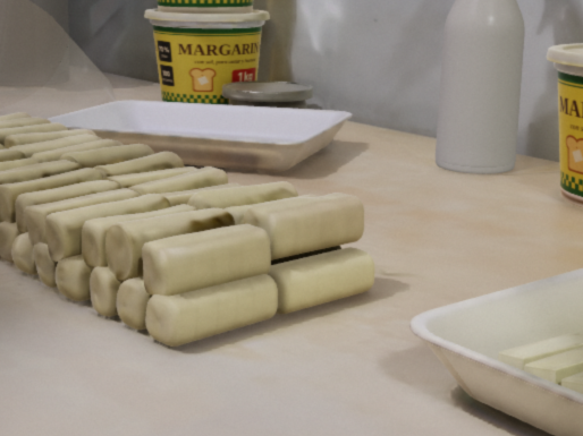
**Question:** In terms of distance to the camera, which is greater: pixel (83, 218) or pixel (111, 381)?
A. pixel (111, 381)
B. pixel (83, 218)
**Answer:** B.

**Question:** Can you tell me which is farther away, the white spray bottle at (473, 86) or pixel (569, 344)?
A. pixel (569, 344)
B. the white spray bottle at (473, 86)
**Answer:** B.

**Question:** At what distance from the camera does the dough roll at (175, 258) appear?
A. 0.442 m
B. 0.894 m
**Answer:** A.

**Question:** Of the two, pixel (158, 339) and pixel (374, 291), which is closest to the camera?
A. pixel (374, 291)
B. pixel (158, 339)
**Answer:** B.

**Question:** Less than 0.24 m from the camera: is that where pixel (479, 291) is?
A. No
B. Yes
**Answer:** A.

